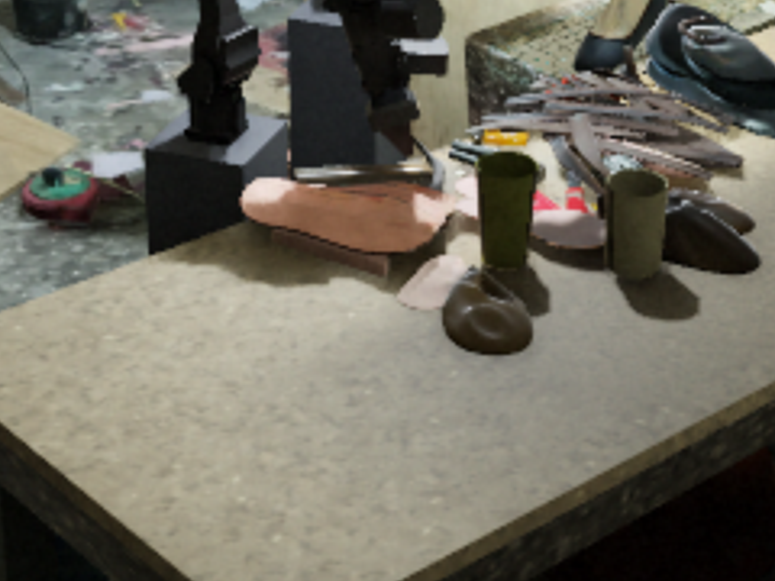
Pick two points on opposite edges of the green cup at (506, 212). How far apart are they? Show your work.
Real span ≈ 14.0 cm
Opposite edges: (506, 151), (506, 271)
Span in pixels = 271 - 151 = 120 px
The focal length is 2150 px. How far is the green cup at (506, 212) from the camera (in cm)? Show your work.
Depth = focal length · real span / span in pixels = 2150 · 14.0 / 120 = 250.8 cm
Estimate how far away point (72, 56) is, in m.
4.343
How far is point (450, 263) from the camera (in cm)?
253.9
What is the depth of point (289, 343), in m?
2.366
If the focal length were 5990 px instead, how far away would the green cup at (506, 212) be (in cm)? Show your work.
Depth = focal length · real span / span in pixels = 5990 · 14.0 / 120 = 698.8 cm
